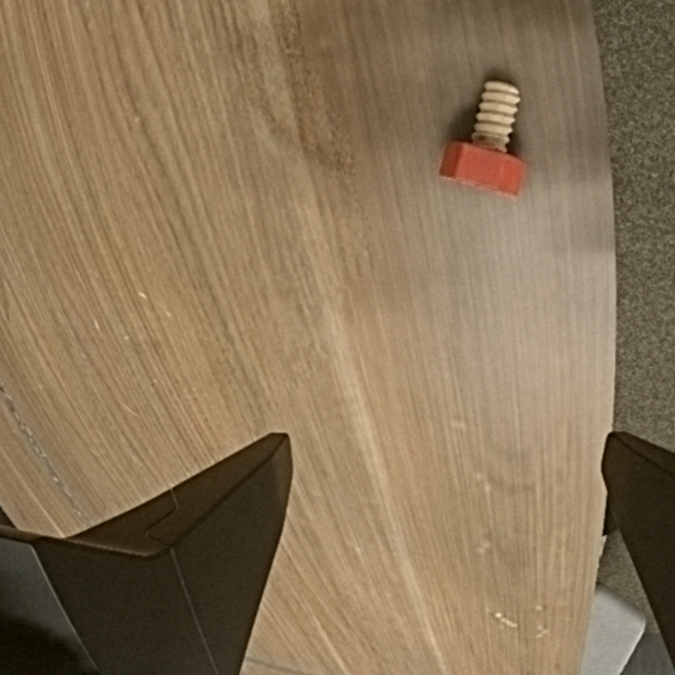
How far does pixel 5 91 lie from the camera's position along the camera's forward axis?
0.230m

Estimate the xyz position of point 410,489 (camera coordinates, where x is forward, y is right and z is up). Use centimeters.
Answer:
(25.8, 3.8, -8.0)

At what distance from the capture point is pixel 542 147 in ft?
0.509

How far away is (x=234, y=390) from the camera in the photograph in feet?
0.881

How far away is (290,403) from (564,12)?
0.694 feet

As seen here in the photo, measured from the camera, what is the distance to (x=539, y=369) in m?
0.196

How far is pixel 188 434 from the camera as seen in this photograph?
0.305 m

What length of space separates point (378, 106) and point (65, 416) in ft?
1.088

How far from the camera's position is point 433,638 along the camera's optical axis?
0.334 m

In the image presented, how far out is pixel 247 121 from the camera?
19.1 cm

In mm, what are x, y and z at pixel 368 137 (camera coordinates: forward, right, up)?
(177, 10, 73)

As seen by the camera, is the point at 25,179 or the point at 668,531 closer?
the point at 668,531

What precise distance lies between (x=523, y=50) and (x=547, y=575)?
0.269 metres

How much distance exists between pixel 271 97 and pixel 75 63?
4.57 inches

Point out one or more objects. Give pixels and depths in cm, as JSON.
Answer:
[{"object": "red screw", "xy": [501, 98], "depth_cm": 14.2}]

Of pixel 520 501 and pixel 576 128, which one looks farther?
pixel 520 501

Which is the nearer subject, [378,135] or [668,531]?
[668,531]

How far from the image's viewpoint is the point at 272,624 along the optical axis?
41.5cm
